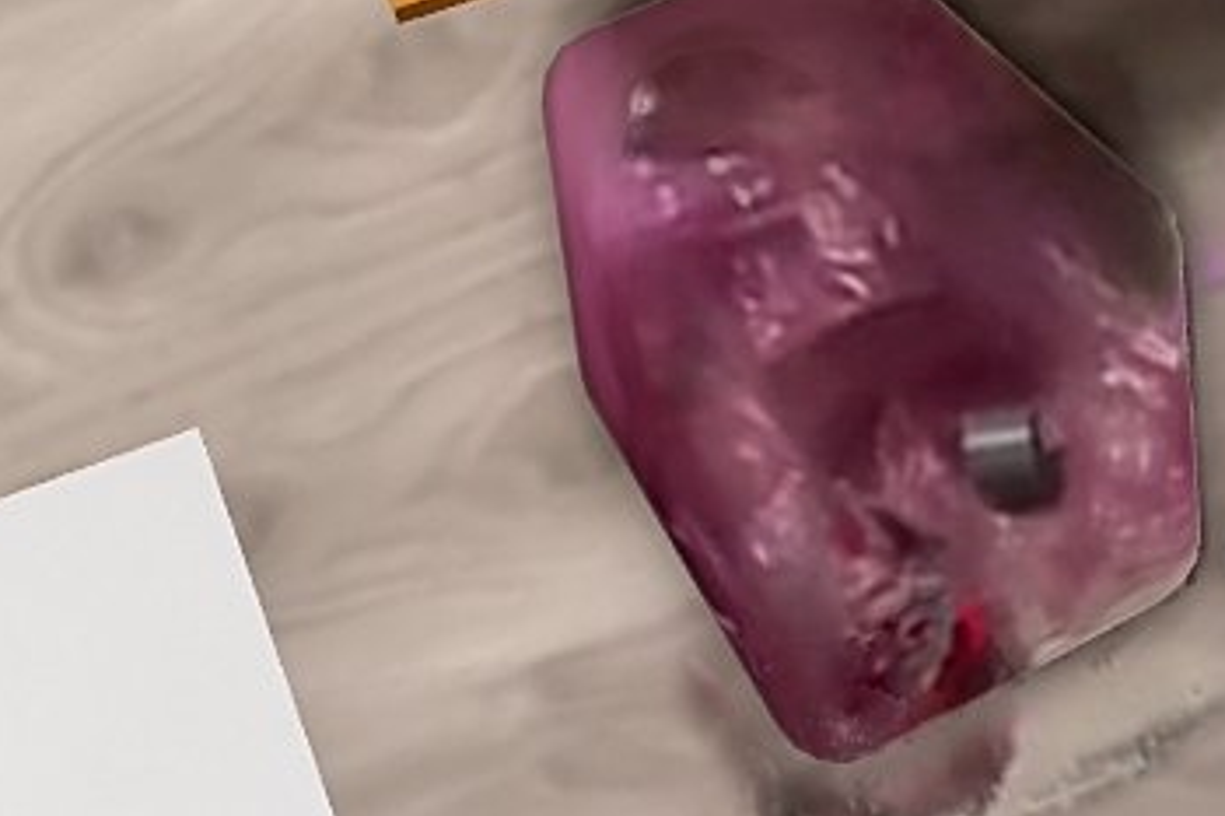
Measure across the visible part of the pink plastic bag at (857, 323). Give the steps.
Actual size ≈ 16.3 cm
Edges: (619, 451), (1134, 175)
Apparent size = sqrt((1134 - 619)^2 + (451 - 175)^2) = 584 px
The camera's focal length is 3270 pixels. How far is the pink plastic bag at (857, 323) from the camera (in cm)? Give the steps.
Distance = focal length * actual size / apparent size = 3270 * 16.3 / 584 = 91.3 cm
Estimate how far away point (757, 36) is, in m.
0.94
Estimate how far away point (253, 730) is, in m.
0.94
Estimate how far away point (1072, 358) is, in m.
0.90
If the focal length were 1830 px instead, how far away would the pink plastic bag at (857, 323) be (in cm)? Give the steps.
Distance = focal length * actual size / apparent size = 1830 * 16.3 / 584 = 51.1 cm
